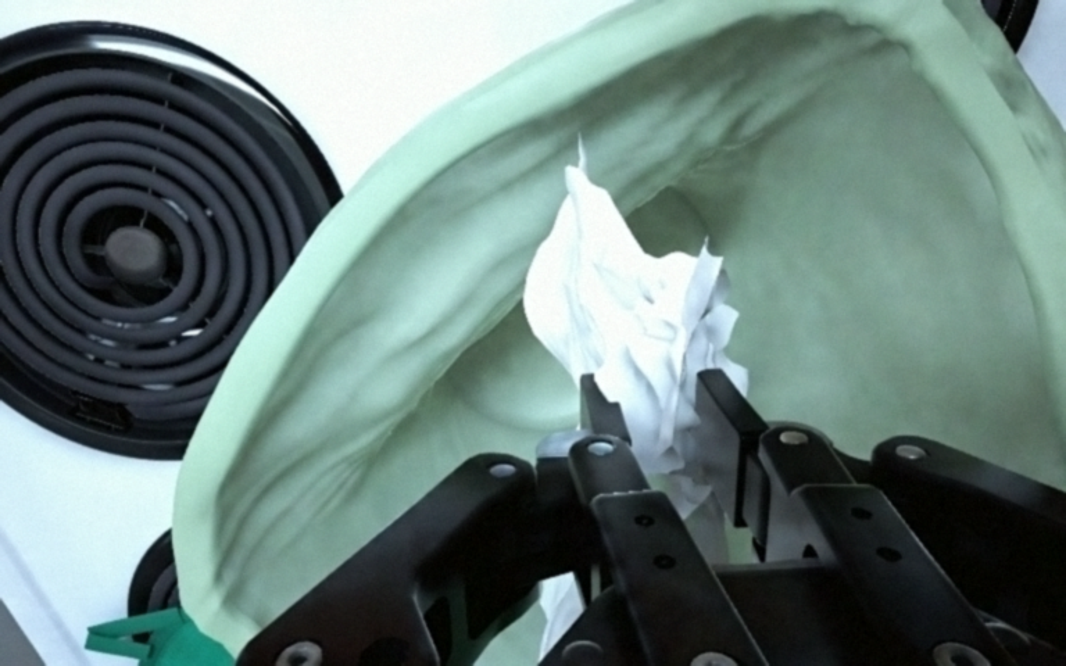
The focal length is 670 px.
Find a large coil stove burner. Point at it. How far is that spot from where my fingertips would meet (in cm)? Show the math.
Where the fingertips would meet: at (647, 404), depth ≈ 16.8 cm
Large coil stove burner: at (125, 255), depth ≈ 36.7 cm
Forward = object depth − fingertip depth = 36.7 − 16.8 = 19.9 cm
Right of the fingertips ≈ -25.0 cm
Down from the fingertips ≈ -6.0 cm
Distance = √(forward² + right² + down²) = √(19.9² + (-25.0)² + (-6.0)²) = 32.5 cm
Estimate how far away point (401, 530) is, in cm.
9.9
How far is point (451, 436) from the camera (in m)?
0.353
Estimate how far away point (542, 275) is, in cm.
19.7
